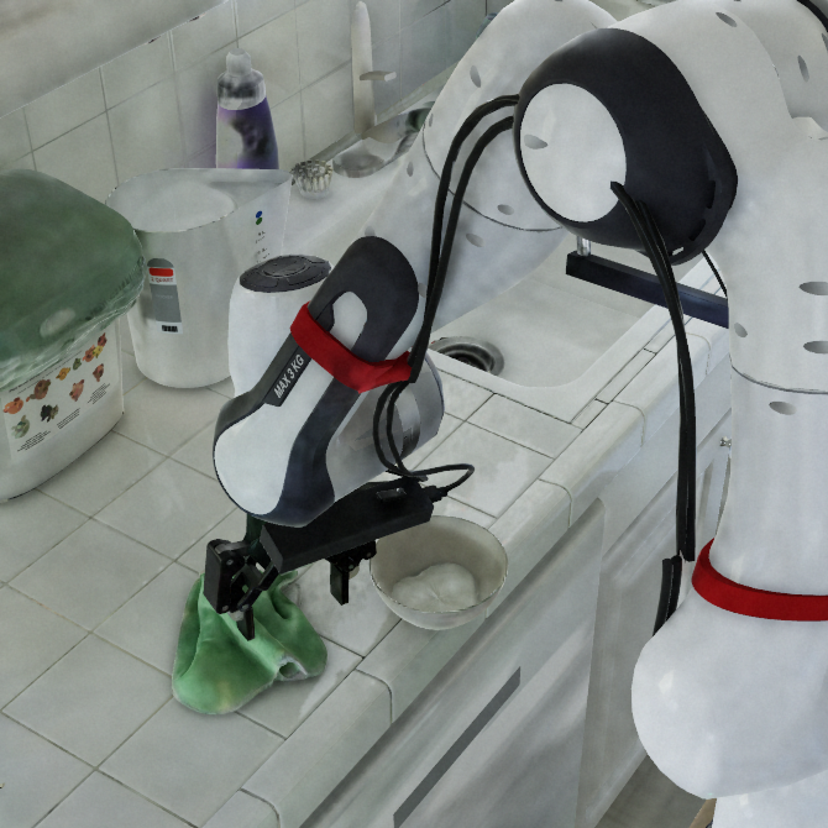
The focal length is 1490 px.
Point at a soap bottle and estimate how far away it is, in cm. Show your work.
Pixel: (250, 125)
Edges: (217, 108), (269, 108)
Apparent size = 269 - 217 = 52 px
True size ≈ 6.2 cm
Distance from the camera = focal length · true size / apparent size = 1490 · 6.2 / 52 = 177.7 cm
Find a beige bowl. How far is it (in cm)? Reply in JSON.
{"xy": [451, 570], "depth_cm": 140.1}
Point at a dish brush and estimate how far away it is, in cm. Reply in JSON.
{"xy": [308, 187], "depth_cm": 192.9}
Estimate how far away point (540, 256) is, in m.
0.908
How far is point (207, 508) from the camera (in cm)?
149.2
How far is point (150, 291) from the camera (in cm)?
154.9
